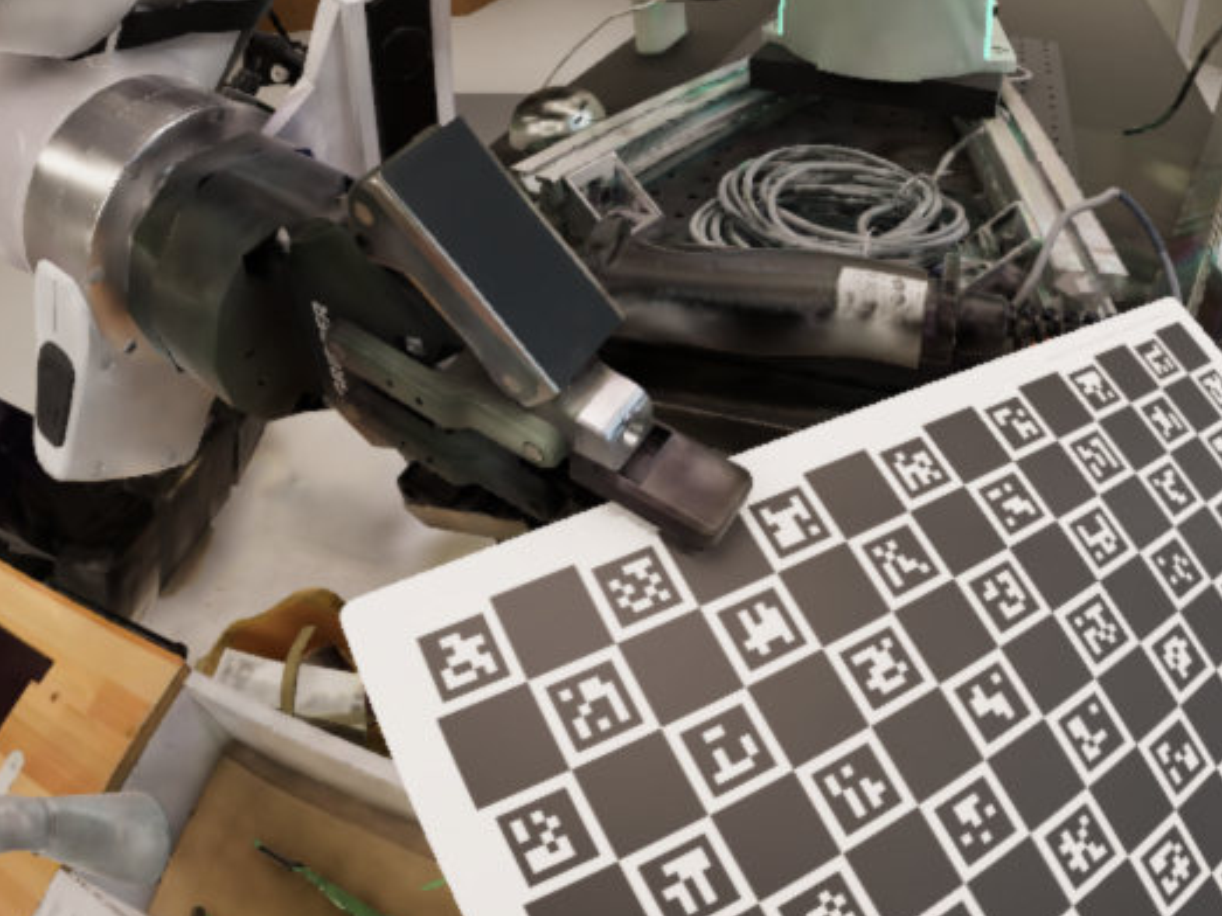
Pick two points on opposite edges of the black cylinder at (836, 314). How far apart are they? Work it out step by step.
Physical size ≈ 4.6 cm
Edges: (833, 354), (843, 253)
Size in pixels = √((843 - 833)² + (354 - 253)²) = 101 px
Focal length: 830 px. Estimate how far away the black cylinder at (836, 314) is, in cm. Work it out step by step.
Depth = focal length · physical size / size in pixels = 830 · 4.6 / 101 = 37.8 cm
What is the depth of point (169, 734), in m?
0.456
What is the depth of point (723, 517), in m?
0.180
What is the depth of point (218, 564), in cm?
126.7
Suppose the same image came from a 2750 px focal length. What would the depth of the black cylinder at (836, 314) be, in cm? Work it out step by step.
Depth = focal length · physical size / size in pixels = 2750 · 4.6 / 101 = 125.2 cm
